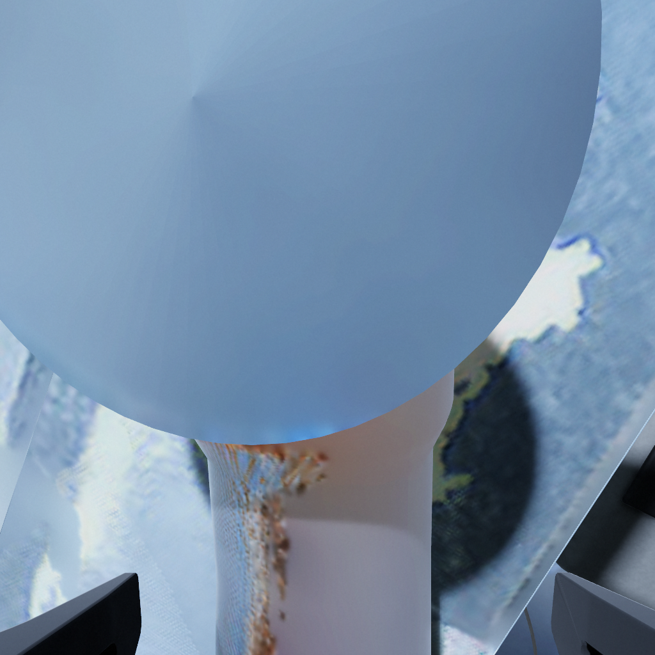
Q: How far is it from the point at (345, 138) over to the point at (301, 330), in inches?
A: Close to 1.2 in.
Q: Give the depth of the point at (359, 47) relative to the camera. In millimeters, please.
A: 86 mm.
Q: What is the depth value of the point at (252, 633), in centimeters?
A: I'd say 15.2 cm.
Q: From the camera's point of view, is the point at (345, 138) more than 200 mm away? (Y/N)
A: N
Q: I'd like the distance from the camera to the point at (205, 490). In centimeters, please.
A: Roughly 22.6 cm from the viewpoint.
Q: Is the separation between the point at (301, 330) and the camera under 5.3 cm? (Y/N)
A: N
